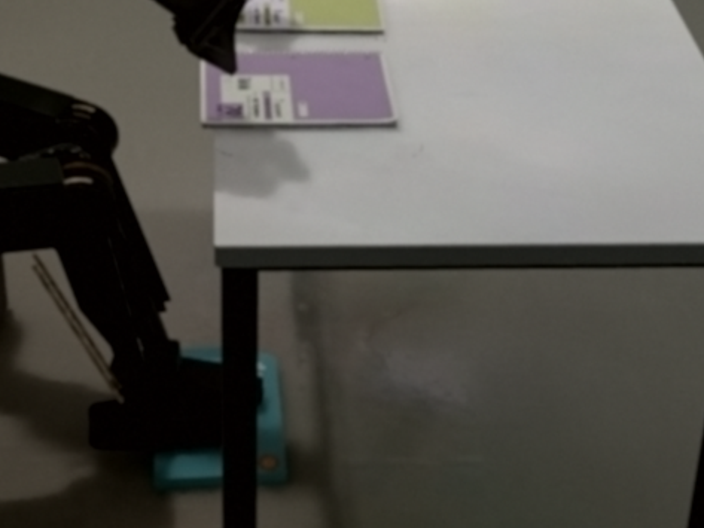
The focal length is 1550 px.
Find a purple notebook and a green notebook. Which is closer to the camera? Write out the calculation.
Purple notebook: at (304, 94), depth ≈ 211.3 cm
Green notebook: at (305, 2), depth ≈ 235.1 cm
Depths: 211.3 < 235.1
Closer: purple notebook
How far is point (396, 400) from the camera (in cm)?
274.5
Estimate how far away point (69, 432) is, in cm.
263.1
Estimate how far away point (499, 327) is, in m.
2.937
